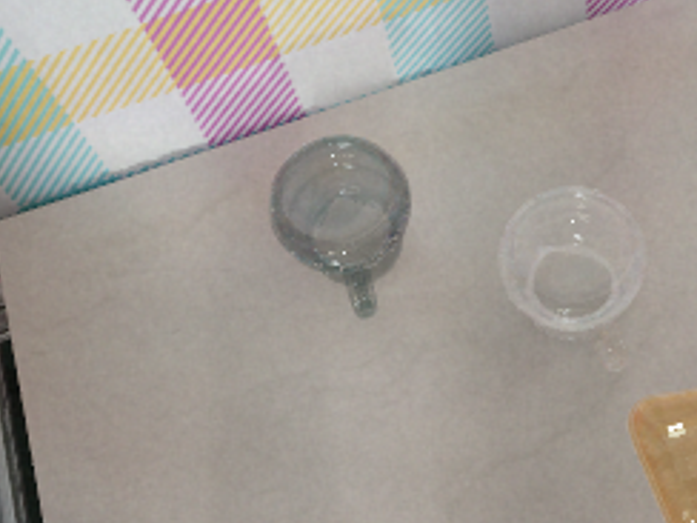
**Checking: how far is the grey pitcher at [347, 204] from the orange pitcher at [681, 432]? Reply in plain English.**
I get 32.5cm.

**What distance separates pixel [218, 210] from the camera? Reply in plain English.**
Close to 101.8cm.

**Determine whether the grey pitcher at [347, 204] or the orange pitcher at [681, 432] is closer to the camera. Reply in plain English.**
The orange pitcher is closest.

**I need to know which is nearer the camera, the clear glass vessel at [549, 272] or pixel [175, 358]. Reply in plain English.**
I'd say the clear glass vessel at [549, 272].

